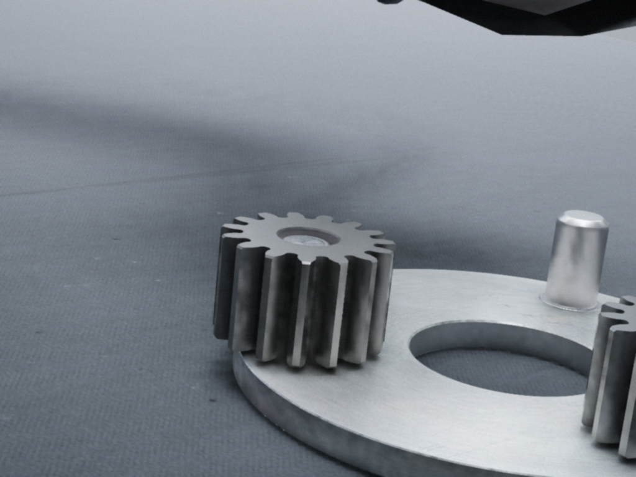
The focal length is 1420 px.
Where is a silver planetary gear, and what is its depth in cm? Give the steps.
Pixel: (250, 308)
Edge pixels: (216, 281), (389, 299)
Apparent size = √((389 − 216)² + (299 − 281)²) = 174 px
Real size ≈ 4.1 cm
Distance from the camera = focal length × real size / apparent size = 1420 × 4.1 / 174 = 33.5 cm
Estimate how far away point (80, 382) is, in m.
0.33
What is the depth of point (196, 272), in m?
0.42
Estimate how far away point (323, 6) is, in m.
1.06
